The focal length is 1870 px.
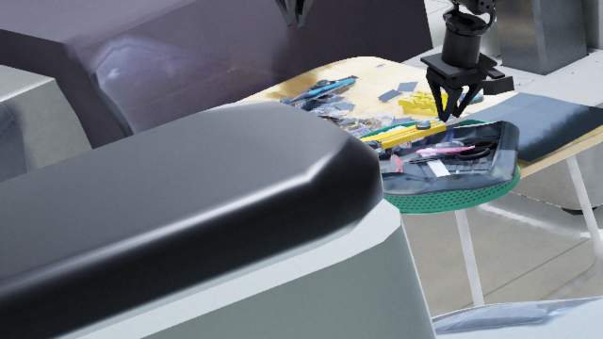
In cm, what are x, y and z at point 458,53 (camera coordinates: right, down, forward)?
(23.8, -17.6, 283.4)

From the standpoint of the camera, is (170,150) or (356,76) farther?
(356,76)

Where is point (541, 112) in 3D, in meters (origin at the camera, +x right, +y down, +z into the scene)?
(0.407, -0.097, 3.173)

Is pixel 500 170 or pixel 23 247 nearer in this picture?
pixel 23 247

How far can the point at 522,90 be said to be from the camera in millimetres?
3399

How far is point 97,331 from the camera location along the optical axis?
5.790 ft

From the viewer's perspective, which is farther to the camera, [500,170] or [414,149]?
[414,149]

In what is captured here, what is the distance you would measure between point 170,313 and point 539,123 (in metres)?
1.460

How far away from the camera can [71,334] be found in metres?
1.743

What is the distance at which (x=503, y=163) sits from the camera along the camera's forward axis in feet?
9.119

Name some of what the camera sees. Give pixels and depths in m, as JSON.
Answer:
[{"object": "yellow utility knife", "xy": [410, 136], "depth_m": 2.971}, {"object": "black handled scissors", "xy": [482, 148], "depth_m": 2.861}]

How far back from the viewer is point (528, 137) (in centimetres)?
307.3

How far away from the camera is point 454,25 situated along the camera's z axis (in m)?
2.818

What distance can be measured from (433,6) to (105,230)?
9.920 feet

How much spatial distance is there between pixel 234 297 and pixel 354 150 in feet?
0.656

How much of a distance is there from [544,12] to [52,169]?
1.661 metres

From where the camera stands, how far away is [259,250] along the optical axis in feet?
5.894

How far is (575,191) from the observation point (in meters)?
3.320
